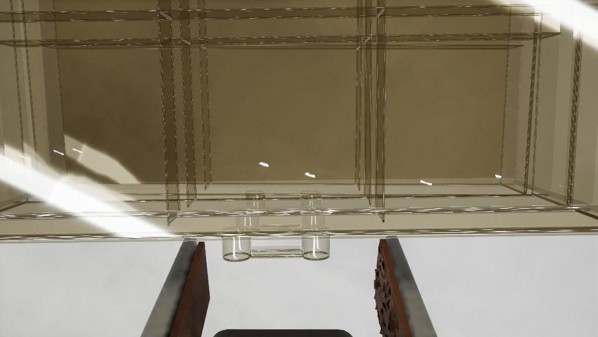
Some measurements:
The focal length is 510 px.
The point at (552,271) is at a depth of 25.7 centimeters.
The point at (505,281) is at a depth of 25.8 centimeters.
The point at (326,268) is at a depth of 25.7 centimeters.
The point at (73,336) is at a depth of 26.2 centimeters.
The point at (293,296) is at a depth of 25.9 centimeters.
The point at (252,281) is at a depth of 25.8 centimeters.
